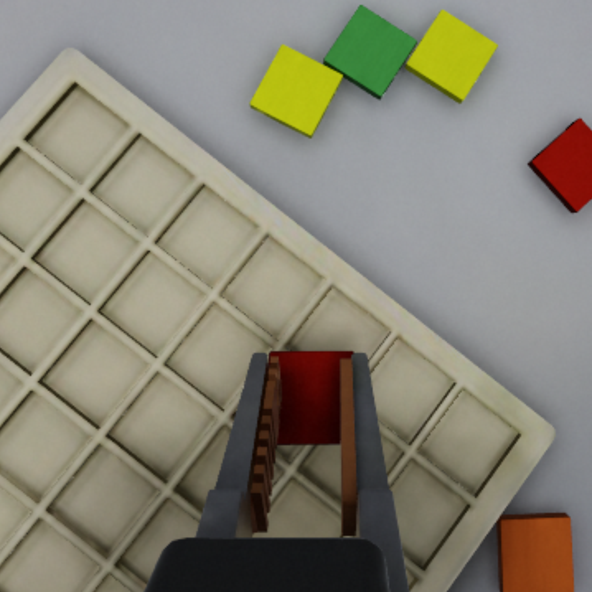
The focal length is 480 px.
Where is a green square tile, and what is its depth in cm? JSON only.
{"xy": [375, 56], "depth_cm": 17.3}
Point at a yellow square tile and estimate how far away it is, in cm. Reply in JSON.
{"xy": [459, 60], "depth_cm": 17.4}
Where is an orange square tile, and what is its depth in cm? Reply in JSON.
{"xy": [535, 569], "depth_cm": 16.2}
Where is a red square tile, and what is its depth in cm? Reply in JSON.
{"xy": [586, 167], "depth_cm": 17.4}
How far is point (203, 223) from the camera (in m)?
0.166
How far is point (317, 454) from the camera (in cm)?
16.2
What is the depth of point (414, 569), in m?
0.159
